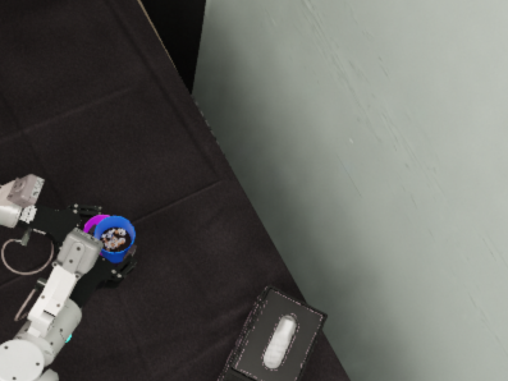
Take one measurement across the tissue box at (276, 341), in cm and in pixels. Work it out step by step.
True size ~ 11.4 cm
Opposite edges: (250, 329), (306, 356)
Size in the image = sqrt((306 - 250)**2 + (356 - 329)**2) = 62 px
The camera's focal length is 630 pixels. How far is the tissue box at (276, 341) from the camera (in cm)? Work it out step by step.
Depth = focal length * true size / size in the image = 630 * 11.4 / 62 = 115.8 cm
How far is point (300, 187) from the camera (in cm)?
173.1
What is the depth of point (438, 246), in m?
1.24
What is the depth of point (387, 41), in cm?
113.8
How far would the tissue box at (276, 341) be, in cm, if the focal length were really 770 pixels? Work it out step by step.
Depth = focal length * true size / size in the image = 770 * 11.4 / 62 = 141.6 cm
